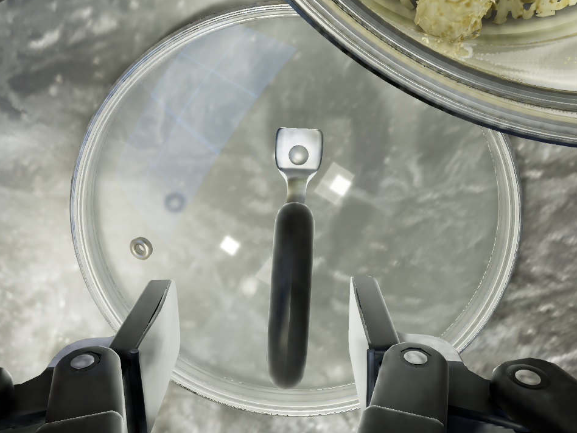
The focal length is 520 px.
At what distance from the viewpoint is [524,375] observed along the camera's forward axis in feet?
0.295

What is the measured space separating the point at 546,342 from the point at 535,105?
16.3 centimetres

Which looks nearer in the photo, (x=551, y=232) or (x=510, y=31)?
(x=510, y=31)

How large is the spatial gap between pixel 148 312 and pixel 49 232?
0.113 metres

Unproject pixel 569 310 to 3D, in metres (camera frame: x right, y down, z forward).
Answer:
(0.117, 0.039, 0.218)

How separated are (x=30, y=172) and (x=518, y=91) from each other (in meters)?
0.177

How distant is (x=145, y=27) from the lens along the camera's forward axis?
180 mm

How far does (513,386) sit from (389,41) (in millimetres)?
63

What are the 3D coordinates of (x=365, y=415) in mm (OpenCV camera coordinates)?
(11, 28, 74)

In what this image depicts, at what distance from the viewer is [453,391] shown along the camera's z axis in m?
0.095

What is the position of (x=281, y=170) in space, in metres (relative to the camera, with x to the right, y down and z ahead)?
(-0.002, -0.015, 0.167)

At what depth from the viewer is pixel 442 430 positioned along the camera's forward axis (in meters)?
0.073

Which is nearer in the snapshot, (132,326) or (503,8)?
(132,326)

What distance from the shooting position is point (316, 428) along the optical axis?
0.810 feet

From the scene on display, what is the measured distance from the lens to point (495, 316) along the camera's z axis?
220mm

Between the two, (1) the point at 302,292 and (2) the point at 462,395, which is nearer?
(2) the point at 462,395

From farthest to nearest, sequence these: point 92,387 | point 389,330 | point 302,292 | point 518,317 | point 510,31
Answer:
point 518,317, point 510,31, point 302,292, point 389,330, point 92,387

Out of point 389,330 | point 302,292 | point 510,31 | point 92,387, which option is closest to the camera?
point 92,387

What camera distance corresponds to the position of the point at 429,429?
71 mm

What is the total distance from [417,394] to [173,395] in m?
0.182

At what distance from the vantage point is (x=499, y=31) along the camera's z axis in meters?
0.163

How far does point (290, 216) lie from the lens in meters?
0.143
